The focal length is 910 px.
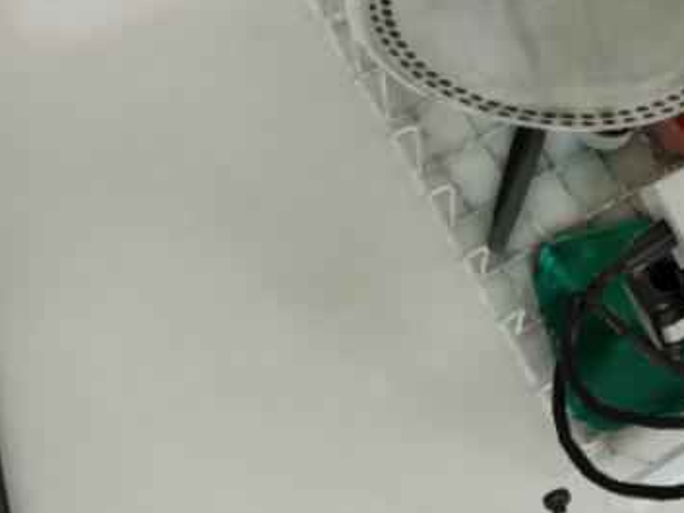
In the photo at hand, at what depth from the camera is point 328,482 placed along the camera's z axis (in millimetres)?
614

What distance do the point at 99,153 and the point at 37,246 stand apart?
0.078 meters

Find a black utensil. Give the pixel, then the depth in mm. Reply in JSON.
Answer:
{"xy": [518, 171], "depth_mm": 631}

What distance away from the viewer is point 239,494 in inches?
24.39

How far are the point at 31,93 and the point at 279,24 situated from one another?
18.6 cm

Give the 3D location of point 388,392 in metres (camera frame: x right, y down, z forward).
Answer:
(0.033, 0.092, 0.622)

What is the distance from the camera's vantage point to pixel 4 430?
64.9 centimetres

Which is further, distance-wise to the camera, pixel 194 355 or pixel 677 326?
pixel 194 355

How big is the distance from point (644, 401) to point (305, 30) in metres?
0.369

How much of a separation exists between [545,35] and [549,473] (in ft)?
0.954

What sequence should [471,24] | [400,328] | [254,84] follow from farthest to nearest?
[254,84] > [400,328] > [471,24]

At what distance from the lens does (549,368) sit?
2.006 feet

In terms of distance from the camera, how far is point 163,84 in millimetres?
695

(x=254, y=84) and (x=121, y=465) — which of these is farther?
(x=254, y=84)

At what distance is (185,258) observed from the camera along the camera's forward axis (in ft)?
2.171

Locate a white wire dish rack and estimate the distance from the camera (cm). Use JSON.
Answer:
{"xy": [322, 18], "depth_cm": 58.4}

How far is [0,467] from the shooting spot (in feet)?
2.098

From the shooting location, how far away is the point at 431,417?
61.5 centimetres

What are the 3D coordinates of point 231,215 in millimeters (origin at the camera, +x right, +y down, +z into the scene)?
(-76, -29, 665)
